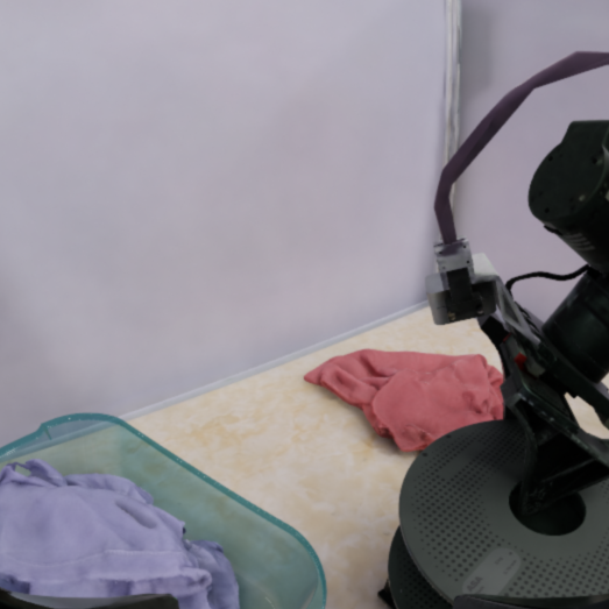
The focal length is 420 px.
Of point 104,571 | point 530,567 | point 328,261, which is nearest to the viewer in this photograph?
point 530,567

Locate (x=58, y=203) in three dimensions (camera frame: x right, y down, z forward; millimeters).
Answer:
(-304, -125, 451)

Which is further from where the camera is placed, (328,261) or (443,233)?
(328,261)

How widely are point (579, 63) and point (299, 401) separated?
0.582 metres

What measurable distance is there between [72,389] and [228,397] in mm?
239

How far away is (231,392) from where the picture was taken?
2.137 ft

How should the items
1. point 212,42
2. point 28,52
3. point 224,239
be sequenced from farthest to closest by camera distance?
point 224,239
point 212,42
point 28,52

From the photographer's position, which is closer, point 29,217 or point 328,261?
point 29,217

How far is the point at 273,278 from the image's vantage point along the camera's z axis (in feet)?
2.357

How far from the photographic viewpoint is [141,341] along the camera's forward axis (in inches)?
23.00

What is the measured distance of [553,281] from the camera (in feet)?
2.767

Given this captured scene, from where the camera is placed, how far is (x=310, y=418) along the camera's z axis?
592mm

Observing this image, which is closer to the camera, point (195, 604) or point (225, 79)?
point (195, 604)

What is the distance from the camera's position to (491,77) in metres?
0.823

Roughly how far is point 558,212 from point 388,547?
354 millimetres

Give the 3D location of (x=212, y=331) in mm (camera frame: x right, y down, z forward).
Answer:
(-147, 43, 665)

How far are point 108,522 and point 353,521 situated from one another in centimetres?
25.1

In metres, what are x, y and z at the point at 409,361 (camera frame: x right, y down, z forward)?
(0.174, 0.095, 0.682)

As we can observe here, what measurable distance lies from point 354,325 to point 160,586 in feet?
2.313

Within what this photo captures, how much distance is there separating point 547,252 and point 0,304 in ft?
3.347

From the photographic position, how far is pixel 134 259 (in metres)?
0.543

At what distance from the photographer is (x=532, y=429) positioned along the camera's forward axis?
0.212m

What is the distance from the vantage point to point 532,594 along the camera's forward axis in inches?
6.34
